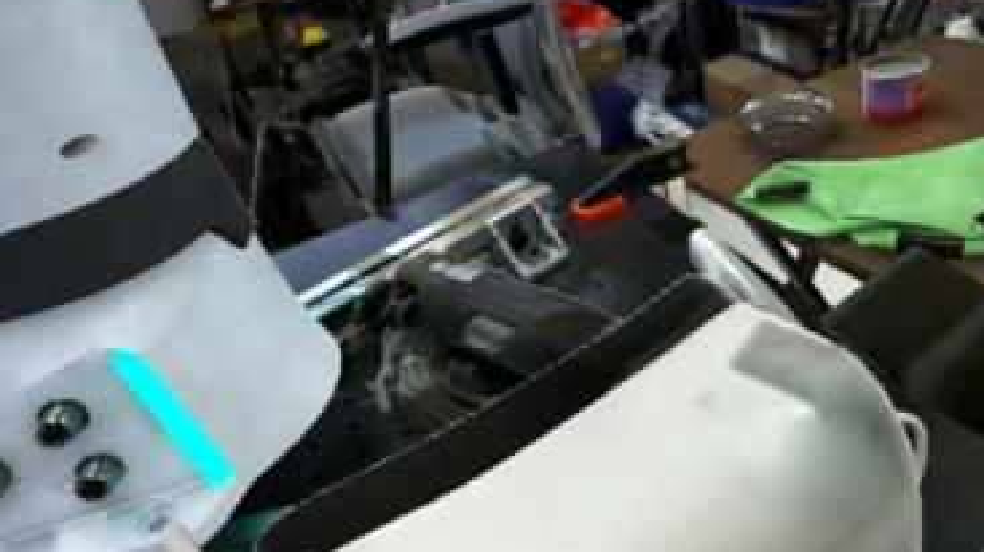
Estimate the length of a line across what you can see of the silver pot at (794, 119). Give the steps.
True size ≈ 9.2 cm
Edge pixels: (742, 129), (828, 115)
Apparent size = √((828 - 742)² + (129 - 115)²) = 87 px
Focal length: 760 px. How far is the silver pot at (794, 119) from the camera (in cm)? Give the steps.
Distance from the camera = focal length × true size / apparent size = 760 × 9.2 / 87 = 80.4 cm
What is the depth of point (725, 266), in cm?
29.0
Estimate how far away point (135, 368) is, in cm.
29.3
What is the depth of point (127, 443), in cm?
31.0
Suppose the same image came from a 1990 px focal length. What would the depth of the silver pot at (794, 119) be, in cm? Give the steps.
Distance from the camera = focal length × true size / apparent size = 1990 × 9.2 / 87 = 210.4 cm
